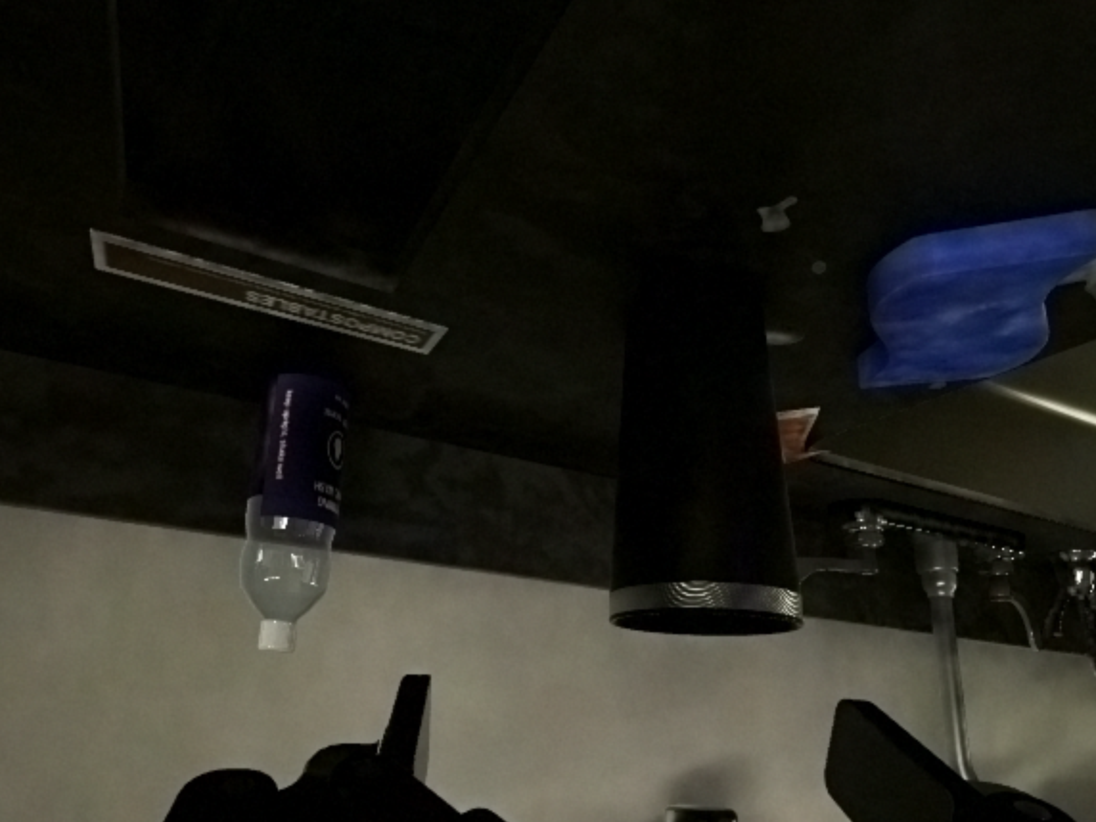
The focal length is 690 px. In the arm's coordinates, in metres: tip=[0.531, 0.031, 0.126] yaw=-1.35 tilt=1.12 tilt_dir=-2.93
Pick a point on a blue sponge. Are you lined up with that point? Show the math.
Blue sponge: pixel (985, 299)
Going straight down, the gripper lands at: (617, 35)
Gap right in the picture ≈ 0.182 m
Gap up in the picture ≈ -0.103 m
Picture right, in the arm's axes = (cos(yaw), sin(yaw)) = (cos(-1.35), sin(-1.35)) = (0.219, -0.976)
Picture up, in the arm's axes = (-sin(yaw), cos(yaw)) = (0.976, 0.219)
Move = gap right · picture right + gap up · picture up = 0.182 · (0.219, -0.976) + (-0.103) · (0.976, 0.219) = (-0.061, -0.200) m
New position = tip + move = (0.531, 0.031) + (-0.061, -0.200) = (0.470, -0.169) m
Distance to move = √((-0.061)² + (-0.200)²) = 0.209 m
Lined up (within 0.02 m)? 0.209 ≥ 0.02, so no
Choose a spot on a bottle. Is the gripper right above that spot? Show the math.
Bottle: pixel (274, 554)
Going straight down, the gripper lands at: (617, 35)
Gap right in the picture ≈ -0.158 m
Gap up in the picture ≈ -0.234 m
Picture right, in the arm's axes = (cos(yaw), sin(yaw)) = (cos(-1.35), sin(-1.35)) = (0.219, -0.976)
Picture up, in the arm's axes = (-sin(yaw), cos(yaw)) = (0.976, 0.219)
Move = gap right · picture right + gap up · picture up = -0.158 · (0.219, -0.976) + (-0.234) · (0.976, 0.219) = (-0.263, 0.103) m
New position = tip + move = (0.531, 0.031) + (-0.263, 0.103) = (0.268, 0.134) m
Distance to move = √((-0.263)² + 0.103²) = 0.282 m
Lined up (within 0.02 m)? 0.282 ≥ 0.02, so no
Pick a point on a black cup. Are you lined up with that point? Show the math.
Black cup: pixel (730, 541)
Going straight down, the gripper lands at: (617, 35)
Gap right in the picture ≈ 0.072 m
Gap up in the picture ≈ -0.119 m
Picture right, in the arm's axes = (cos(yaw), sin(yaw)) = (cos(-1.35), sin(-1.35)) = (0.219, -0.976)
Picture up, in the arm's axes = (-sin(yaw), cos(yaw)) = (0.976, 0.219)
Move = gap right · picture right + gap up · picture up = 0.072 · (0.219, -0.976) + (-0.119) · (0.976, 0.219) = (-0.100, -0.096) m
New position = tip + move = (0.531, 0.031) + (-0.100, -0.096) = (0.431, -0.065) m
Distance to move = √((-0.100)² + (-0.096)²) = 0.139 m
Lined up (within 0.02 m)? 0.139 ≥ 0.02, so no
